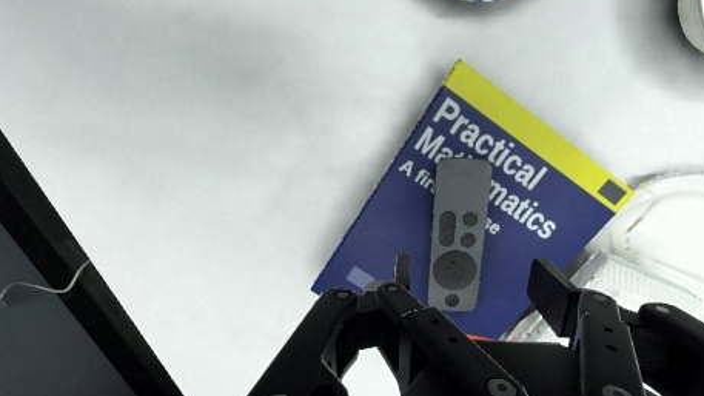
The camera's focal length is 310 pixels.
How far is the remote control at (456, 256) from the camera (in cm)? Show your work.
Physical span ≈ 13.8 cm
Endpoints: (452, 311), (465, 157)
Apparent span = √((465 − 452)² + (311 − 157)²) = 155 px
Depth = focal length × physical span ÷ apparent span = 310 × 13.8 ÷ 155 = 27.6 cm
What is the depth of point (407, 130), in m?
0.293
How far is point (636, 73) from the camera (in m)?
0.271
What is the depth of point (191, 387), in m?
0.400
